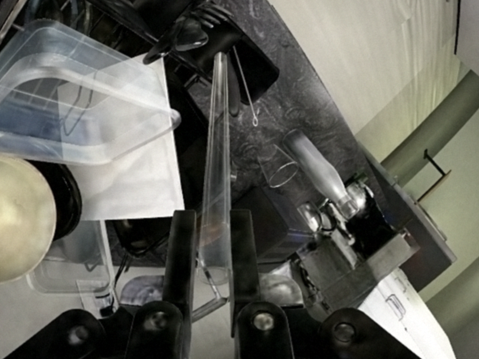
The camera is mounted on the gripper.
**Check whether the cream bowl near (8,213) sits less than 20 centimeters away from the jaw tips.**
no

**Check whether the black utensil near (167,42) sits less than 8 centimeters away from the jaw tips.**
no

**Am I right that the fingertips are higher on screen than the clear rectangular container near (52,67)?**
no

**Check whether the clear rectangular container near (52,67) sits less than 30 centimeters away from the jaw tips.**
yes

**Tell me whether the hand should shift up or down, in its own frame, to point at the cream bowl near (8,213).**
down

